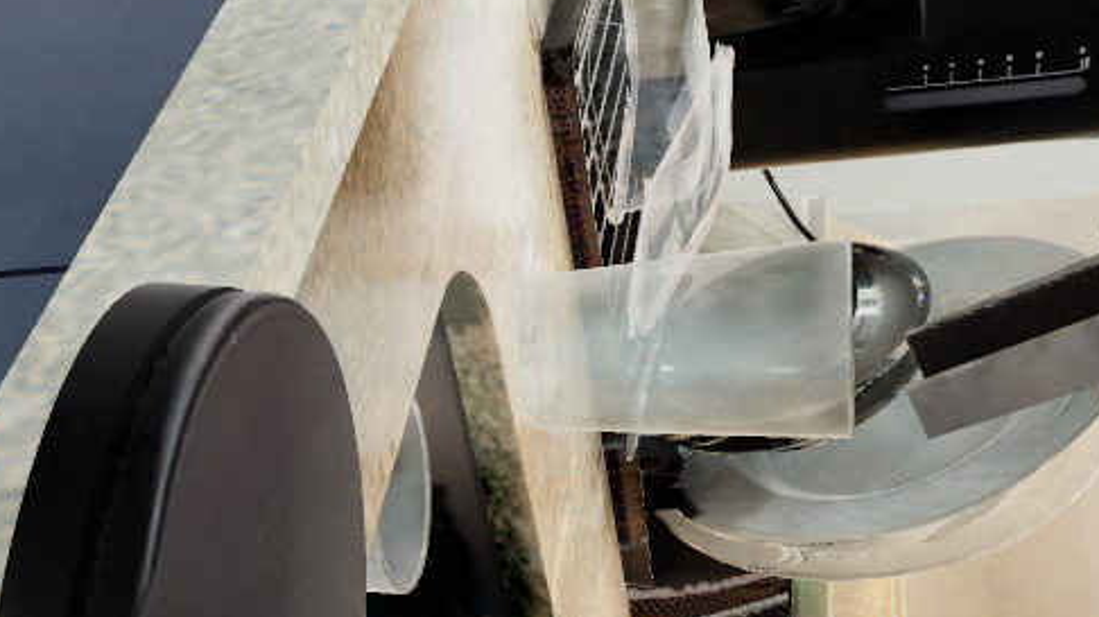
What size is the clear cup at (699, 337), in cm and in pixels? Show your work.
Actual span ≈ 13.7 cm
Endpoints: (513, 337), (852, 337)
Span in the image = 852 - 513 = 339 px
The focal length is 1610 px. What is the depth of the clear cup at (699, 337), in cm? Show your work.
Distance = focal length × actual span / span in the image = 1610 × 13.7 / 339 = 65.1 cm
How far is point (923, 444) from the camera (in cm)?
92.3
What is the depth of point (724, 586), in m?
0.974
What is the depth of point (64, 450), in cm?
25.9
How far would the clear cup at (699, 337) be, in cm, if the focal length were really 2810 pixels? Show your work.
Distance = focal length × actual span / span in the image = 2810 × 13.7 / 339 = 113.6 cm
